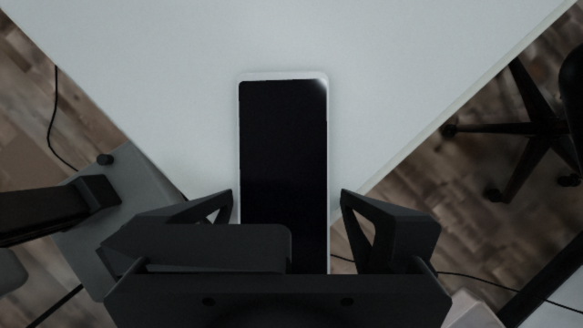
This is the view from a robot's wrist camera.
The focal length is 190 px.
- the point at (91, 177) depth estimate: 65 centimetres.
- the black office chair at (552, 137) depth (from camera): 78 centimetres.
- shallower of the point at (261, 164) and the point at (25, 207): The point at (261, 164).
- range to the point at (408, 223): 8 centimetres.
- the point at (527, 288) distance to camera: 93 centimetres.
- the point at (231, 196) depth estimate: 16 centimetres.
